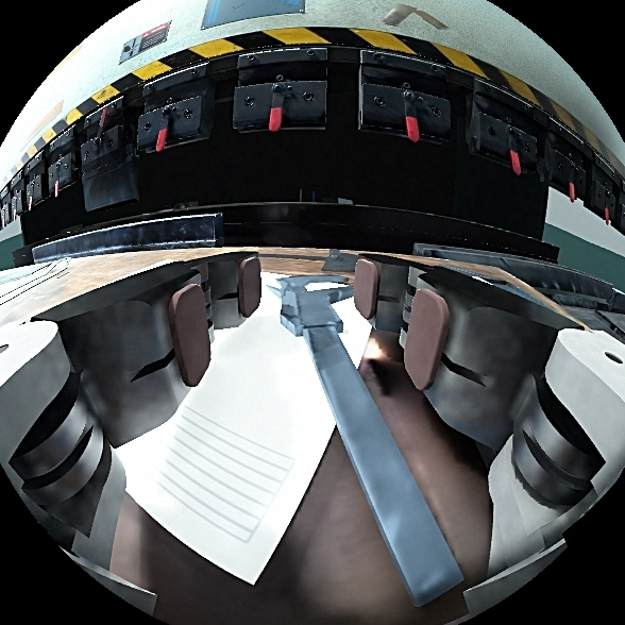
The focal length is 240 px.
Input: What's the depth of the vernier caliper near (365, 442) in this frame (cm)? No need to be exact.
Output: 7
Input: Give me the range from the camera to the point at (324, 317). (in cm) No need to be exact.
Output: 15
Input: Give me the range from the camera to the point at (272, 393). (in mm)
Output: 101
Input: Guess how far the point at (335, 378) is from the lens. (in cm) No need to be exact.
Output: 10
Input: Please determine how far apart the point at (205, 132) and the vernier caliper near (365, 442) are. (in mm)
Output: 495
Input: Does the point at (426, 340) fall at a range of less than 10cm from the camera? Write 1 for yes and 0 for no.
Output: 1
